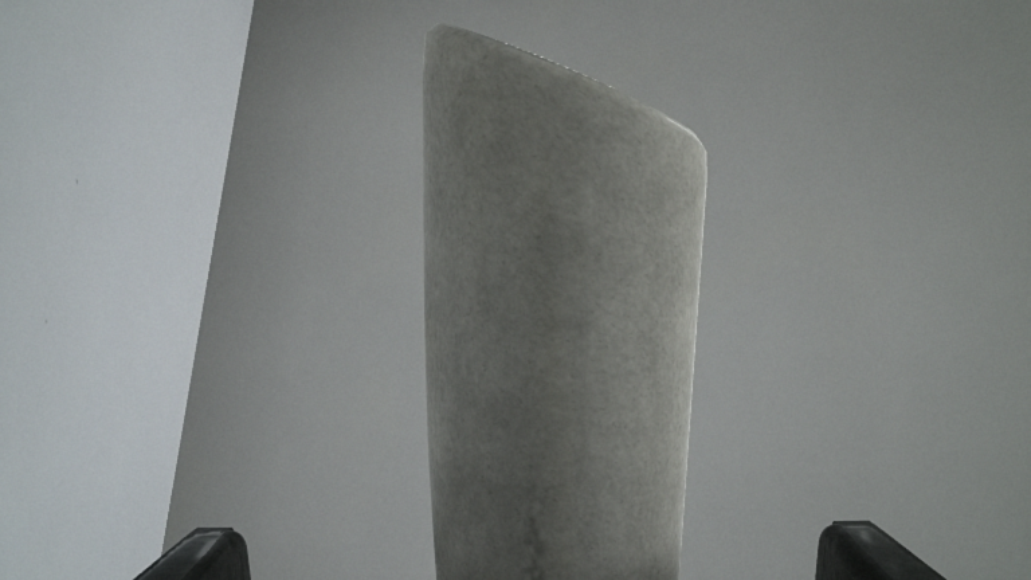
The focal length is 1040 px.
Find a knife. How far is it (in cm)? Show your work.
Location: (573, 388)
Edge pixels: (424, 301), (698, 301)
Span in the image = 698 - 424 = 274 px
True span: about 3.4 cm
Distance = focal length * true span / span in the image = 1040 * 3.4 / 274 = 12.9 cm
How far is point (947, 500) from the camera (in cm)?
38.0
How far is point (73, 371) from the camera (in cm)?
29.3
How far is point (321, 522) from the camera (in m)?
0.38
